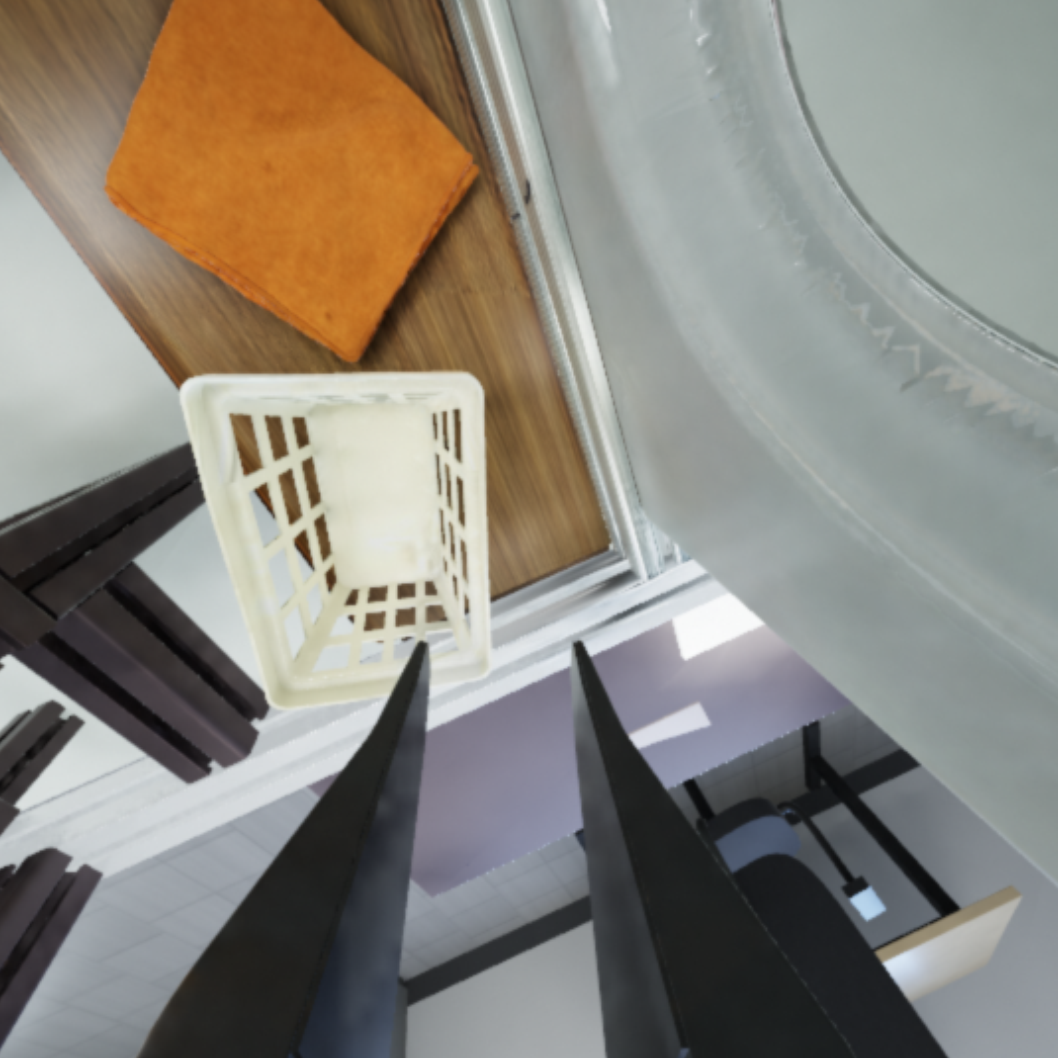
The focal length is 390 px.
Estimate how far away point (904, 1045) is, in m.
0.85
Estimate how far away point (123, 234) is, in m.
0.15
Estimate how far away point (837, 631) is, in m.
0.10
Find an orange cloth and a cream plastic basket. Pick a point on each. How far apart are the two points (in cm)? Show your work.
Orange cloth: at (244, 157), depth ≈ 14.5 cm
Cream plastic basket: at (386, 465), depth ≈ 20.8 cm
Gap across the image ≈ 11.8 cm
Depth gap = 20.8 − 14.5 = 6.3 cm
Distance = √(gap across the image² + depth gap²) = √(11.8² + 6.3²) = 13.4 cm
